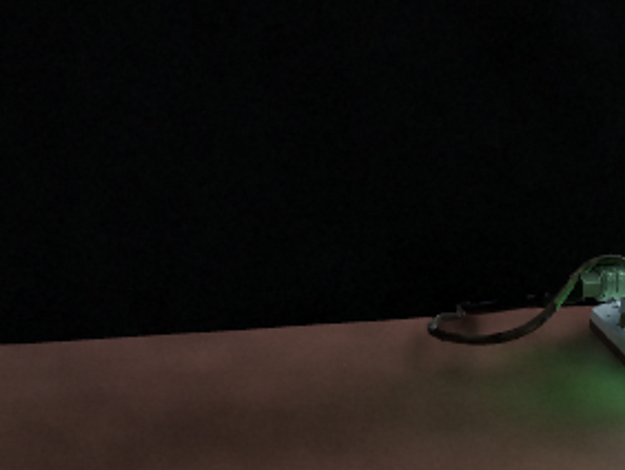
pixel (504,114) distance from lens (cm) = 60
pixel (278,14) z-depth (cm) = 56
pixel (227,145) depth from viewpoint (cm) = 56
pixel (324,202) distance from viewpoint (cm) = 58
